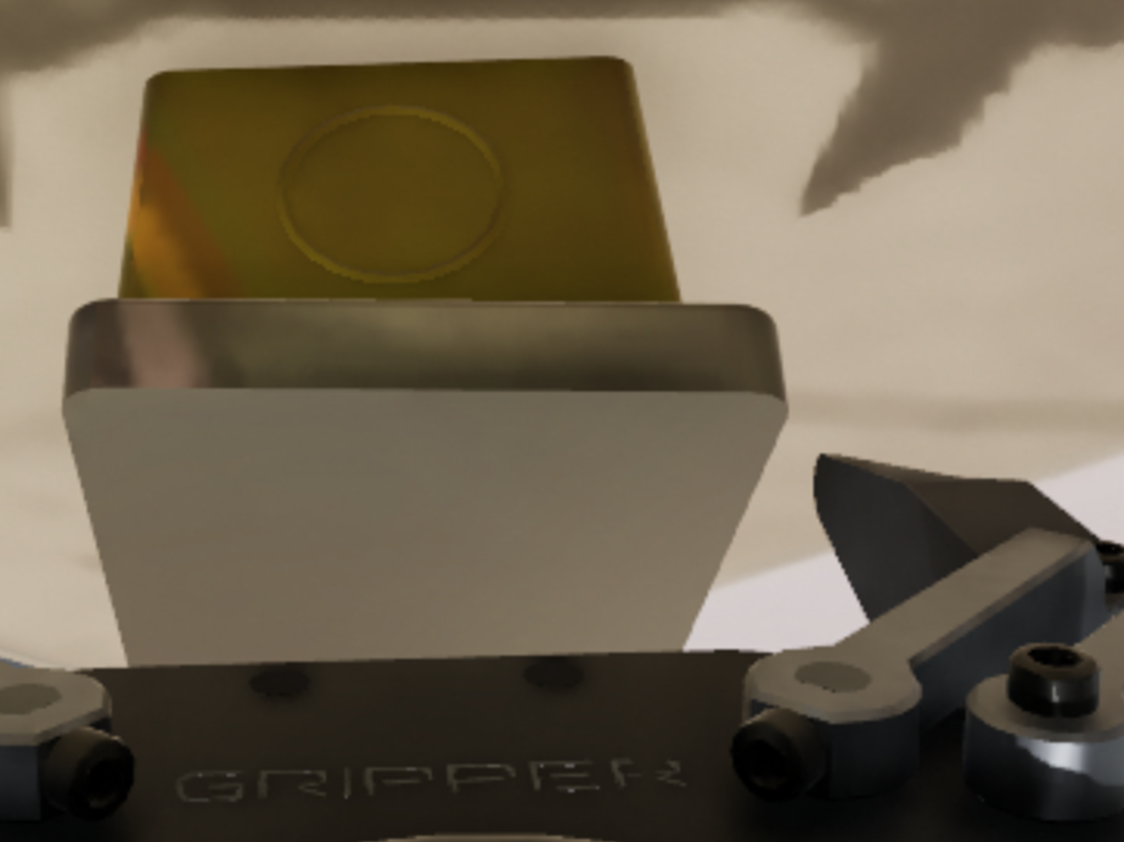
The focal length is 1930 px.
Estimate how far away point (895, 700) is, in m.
0.120
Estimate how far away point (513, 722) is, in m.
0.133
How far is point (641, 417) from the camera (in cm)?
19.4
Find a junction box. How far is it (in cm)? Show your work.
Pixel: (253, 445)
Endpoints: (65, 370), (779, 349)
Size in pixels = √((779 − 65)² + (370 − 349)²) = 714 px
Actual size ≈ 7.1 cm
Distance from the camera = focal length × actual size / size in pixels = 1930 × 7.1 / 714 = 19.2 cm
